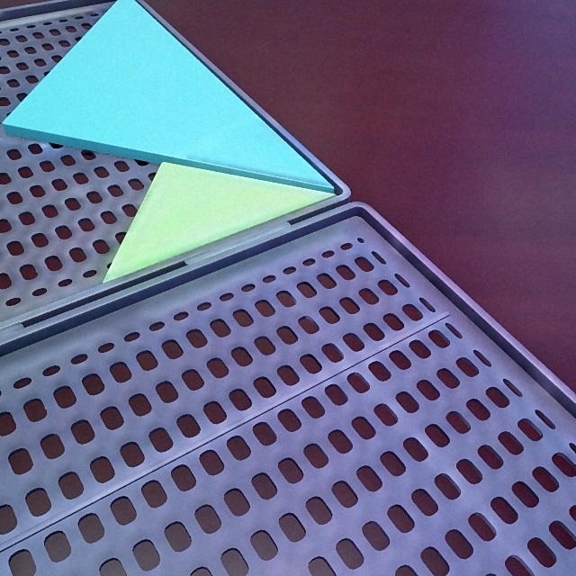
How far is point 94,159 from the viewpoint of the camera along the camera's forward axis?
0.606ft

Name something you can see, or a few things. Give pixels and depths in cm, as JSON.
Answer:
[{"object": "small yellow-green triangle", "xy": [216, 211], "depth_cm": 16.8}, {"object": "large light blue triangle", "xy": [167, 95], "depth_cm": 20.4}, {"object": "perforated tray", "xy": [188, 281], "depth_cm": 15.5}]

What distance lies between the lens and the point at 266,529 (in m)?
0.12

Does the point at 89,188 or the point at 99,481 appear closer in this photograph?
the point at 99,481

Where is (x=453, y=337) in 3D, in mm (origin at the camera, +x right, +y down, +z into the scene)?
(39, 11, 151)

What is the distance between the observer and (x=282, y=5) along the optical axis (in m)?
0.27

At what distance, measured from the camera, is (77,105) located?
0.643ft

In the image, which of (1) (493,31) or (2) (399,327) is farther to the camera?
(1) (493,31)

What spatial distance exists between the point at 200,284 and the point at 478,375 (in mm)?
67

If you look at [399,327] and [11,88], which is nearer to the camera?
[399,327]

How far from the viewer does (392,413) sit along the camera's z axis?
13.6cm

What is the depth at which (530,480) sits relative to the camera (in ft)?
0.42

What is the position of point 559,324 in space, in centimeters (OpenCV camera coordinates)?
(6.7, 0.9, 15.9)

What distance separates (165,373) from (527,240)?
0.350 feet

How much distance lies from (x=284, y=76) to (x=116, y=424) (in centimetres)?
14.7

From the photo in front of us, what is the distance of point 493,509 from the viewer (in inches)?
4.90

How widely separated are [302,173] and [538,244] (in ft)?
0.22

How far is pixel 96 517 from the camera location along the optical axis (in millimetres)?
117
